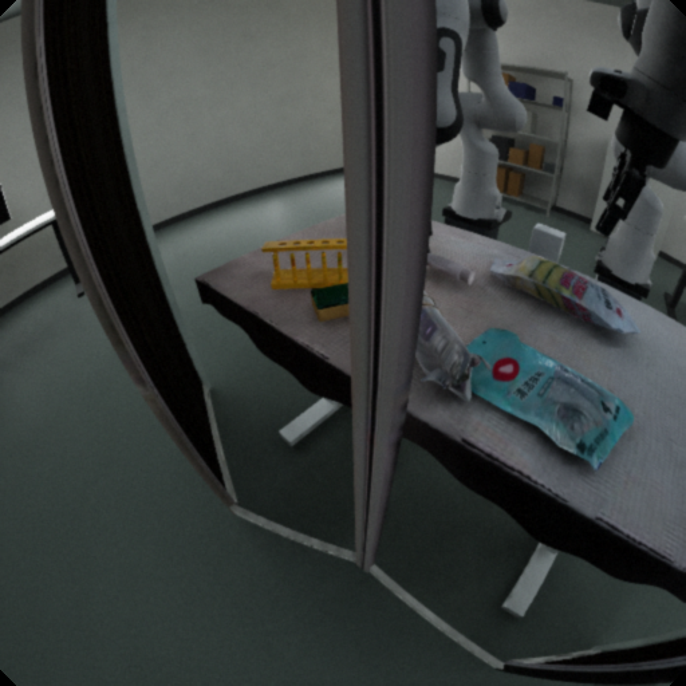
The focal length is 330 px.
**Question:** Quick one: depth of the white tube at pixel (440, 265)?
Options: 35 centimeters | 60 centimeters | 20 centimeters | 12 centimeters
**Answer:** 60 centimeters

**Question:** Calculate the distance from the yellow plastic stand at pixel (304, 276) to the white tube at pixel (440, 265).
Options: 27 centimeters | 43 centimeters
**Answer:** 27 centimeters

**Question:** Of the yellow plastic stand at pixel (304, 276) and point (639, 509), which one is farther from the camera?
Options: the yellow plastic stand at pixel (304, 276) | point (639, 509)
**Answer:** the yellow plastic stand at pixel (304, 276)

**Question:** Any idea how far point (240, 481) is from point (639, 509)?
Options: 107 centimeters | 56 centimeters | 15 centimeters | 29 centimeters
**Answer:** 107 centimeters

